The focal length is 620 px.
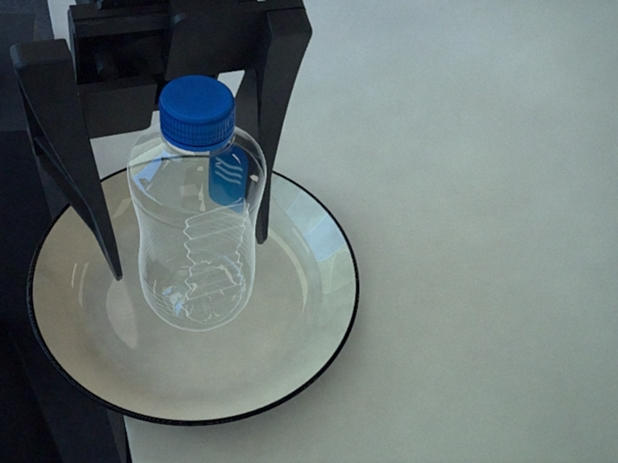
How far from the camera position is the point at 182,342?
351mm

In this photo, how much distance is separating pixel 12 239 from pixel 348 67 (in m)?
0.316

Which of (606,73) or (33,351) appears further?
(33,351)

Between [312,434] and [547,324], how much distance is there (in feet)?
0.570

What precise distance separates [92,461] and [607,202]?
777 mm

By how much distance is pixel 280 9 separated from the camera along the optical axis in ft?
0.903

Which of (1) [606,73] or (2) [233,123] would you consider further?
(1) [606,73]

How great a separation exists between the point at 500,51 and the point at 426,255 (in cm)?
27.5

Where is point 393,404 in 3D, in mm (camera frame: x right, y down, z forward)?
(48, 98, 355)

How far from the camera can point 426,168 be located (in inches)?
18.97

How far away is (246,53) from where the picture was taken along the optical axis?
30.3cm

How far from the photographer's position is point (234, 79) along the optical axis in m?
0.518

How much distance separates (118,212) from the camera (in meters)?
0.393

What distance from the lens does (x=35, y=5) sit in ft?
5.890

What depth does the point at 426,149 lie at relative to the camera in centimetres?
49.5

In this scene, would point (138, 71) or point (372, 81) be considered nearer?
point (138, 71)

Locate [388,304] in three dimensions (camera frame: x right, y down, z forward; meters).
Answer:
(0.050, 0.046, 0.397)
